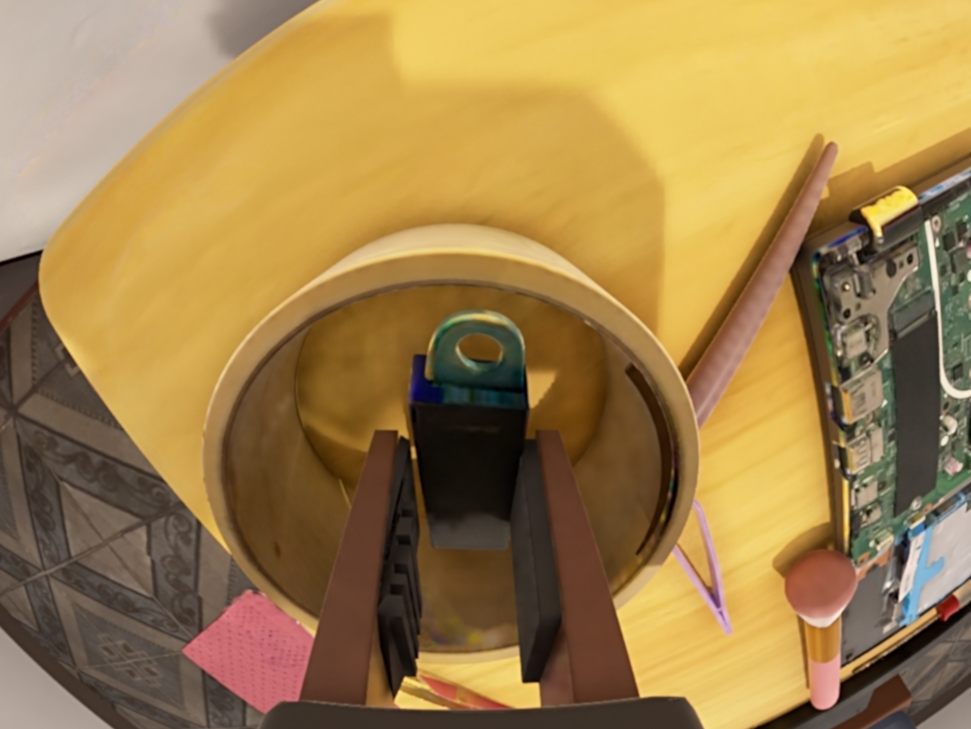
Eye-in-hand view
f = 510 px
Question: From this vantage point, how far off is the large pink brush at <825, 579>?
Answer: approx. 141 mm

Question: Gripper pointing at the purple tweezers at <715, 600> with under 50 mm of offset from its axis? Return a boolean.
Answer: false

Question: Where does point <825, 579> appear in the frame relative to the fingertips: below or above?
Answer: below

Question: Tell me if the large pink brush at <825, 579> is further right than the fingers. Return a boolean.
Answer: true

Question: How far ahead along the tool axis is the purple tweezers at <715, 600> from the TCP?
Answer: approx. 15 mm

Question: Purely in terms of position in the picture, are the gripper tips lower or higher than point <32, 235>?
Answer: lower

